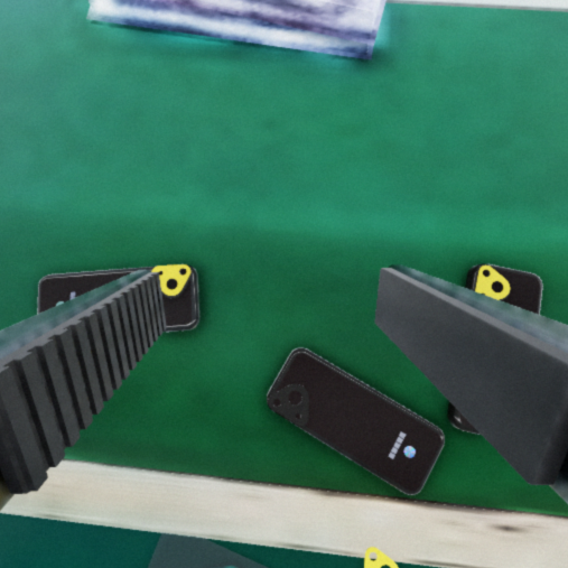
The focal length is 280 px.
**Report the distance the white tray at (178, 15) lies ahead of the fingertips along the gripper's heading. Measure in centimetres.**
17.7

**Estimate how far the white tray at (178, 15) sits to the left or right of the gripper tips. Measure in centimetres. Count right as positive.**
-6.9

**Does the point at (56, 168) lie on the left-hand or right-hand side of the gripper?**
left

